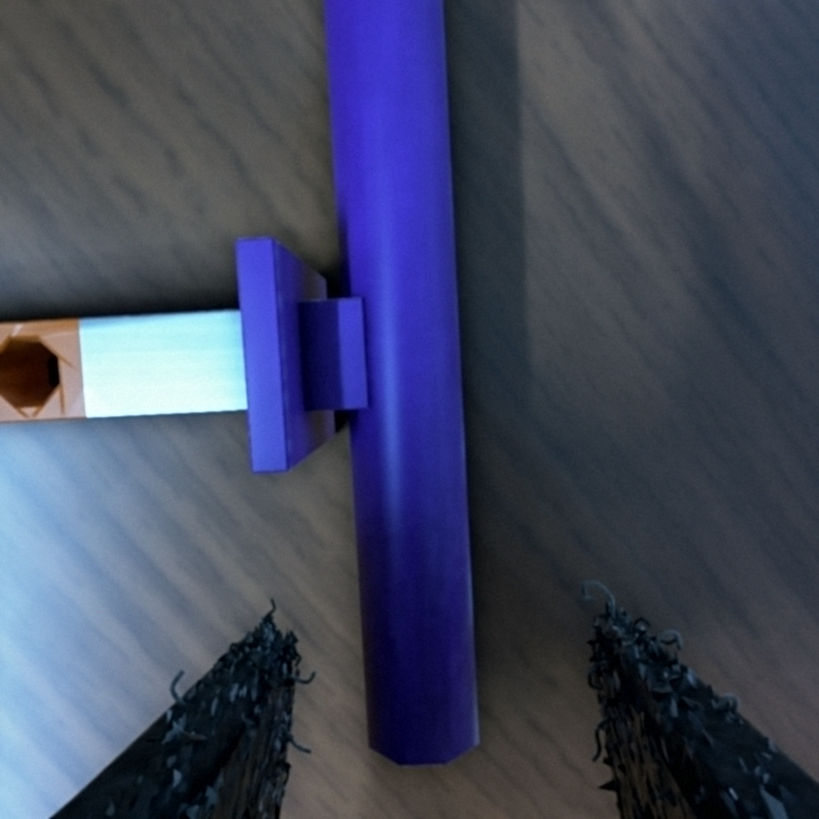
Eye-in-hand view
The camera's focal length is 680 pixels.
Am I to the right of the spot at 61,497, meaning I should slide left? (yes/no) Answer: Yes.
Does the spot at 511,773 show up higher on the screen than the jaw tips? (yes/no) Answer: No.
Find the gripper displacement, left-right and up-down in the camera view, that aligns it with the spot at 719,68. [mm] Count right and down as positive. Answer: [44, -65]
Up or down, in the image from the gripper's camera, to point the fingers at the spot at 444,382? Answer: up
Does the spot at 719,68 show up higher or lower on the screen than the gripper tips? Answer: Higher.
